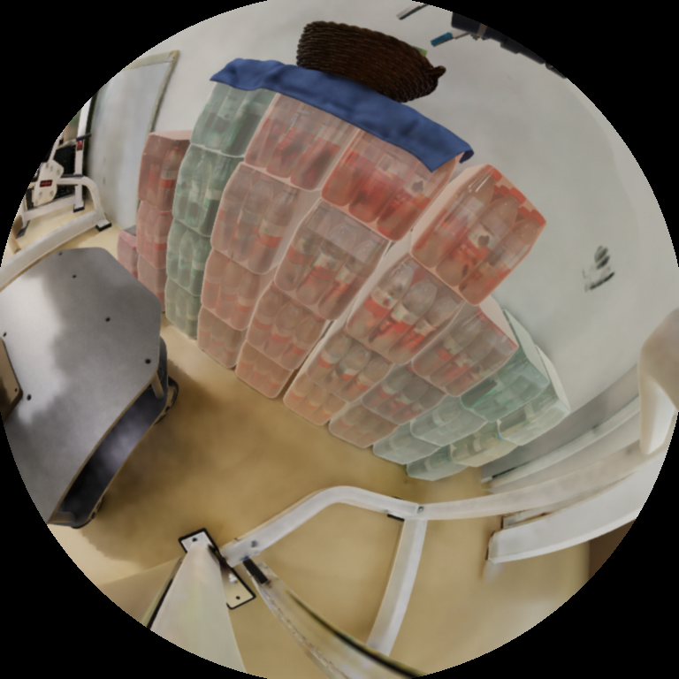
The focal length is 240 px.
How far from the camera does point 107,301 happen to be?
0.320m

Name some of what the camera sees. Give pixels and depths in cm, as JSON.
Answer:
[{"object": "blue towel", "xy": [370, 104], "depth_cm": 25.4}]

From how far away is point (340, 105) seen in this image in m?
0.262

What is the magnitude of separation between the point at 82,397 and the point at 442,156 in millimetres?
694

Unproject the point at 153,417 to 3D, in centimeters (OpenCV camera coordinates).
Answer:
(-39.0, 16.4, 37.6)

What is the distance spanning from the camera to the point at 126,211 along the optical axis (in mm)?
800

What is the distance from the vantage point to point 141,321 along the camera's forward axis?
13.62 inches

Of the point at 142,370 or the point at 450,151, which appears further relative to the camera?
the point at 142,370

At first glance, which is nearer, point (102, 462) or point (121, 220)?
point (102, 462)

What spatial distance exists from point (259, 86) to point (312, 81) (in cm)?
10.1

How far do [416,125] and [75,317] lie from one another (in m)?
0.699

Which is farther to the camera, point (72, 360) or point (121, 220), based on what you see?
point (121, 220)

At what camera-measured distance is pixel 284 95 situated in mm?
260

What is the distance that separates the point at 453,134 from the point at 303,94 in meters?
0.263

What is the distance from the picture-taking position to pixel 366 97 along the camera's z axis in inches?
9.81

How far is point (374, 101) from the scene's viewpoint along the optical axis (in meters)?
0.249

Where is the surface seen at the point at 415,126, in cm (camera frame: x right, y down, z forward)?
(11.9, -33.1, 25.4)

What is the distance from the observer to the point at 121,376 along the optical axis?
0.901 feet
